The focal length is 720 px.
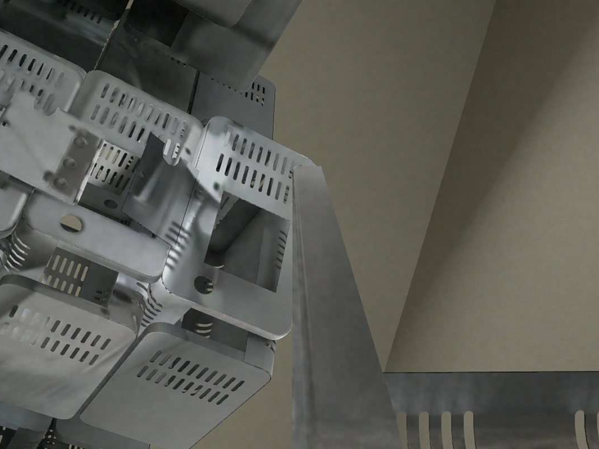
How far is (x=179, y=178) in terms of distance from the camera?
0.587 metres

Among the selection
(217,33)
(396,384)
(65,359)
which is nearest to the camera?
(396,384)

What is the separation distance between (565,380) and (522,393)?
0.016 m

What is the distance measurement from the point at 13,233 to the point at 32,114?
0.096 meters

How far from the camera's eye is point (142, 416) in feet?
2.104

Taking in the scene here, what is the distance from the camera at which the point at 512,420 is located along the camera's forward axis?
26.4 centimetres

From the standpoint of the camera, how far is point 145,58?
85.3cm

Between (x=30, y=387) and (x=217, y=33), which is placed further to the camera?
(x=217, y=33)

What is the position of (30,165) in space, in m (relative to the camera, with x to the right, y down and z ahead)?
(-0.198, -0.043, 0.528)

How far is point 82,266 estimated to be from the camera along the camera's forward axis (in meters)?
0.803

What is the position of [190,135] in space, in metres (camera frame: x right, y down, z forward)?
(-0.098, -0.080, 0.642)

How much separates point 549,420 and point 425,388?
0.048 metres

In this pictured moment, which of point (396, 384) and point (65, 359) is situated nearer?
point (396, 384)

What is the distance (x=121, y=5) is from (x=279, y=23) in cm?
18.3

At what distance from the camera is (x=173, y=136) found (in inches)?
24.85

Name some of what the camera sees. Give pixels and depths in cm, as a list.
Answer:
- grey metal chassis [333,381]: 7.9 cm

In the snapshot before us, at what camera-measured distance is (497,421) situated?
0.263m

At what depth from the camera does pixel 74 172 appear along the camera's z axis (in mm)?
547
